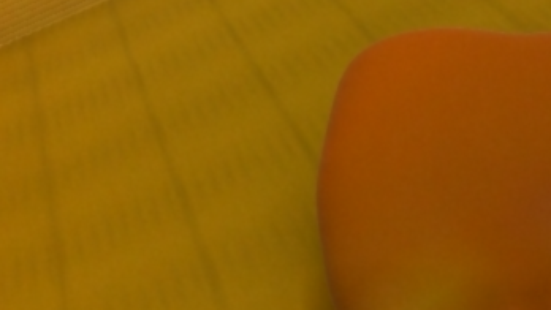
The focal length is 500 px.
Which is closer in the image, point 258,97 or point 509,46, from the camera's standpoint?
point 509,46

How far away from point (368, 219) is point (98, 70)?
18.9 cm

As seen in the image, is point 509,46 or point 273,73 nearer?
point 509,46

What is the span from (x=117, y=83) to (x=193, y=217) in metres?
0.090

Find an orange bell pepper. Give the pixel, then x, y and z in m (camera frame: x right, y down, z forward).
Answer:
(491, 249), at (0.032, 0.014, 0.071)

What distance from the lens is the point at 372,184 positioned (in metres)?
0.081

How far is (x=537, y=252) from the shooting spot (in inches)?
2.71

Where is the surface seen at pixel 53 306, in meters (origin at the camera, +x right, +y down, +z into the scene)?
(-0.070, 0.048, 0.154)

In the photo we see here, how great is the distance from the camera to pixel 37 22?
0.275 m

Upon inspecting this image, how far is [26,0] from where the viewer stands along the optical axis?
272mm

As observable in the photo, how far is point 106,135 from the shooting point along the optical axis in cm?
20.3

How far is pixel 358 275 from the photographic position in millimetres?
76

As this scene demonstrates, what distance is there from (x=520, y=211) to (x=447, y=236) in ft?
0.037

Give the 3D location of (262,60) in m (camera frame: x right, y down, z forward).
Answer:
(-0.005, -0.037, 0.210)

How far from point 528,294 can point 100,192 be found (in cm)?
15.2

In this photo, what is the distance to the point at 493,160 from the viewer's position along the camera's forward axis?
78 mm

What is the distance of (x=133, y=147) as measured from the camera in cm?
19.4
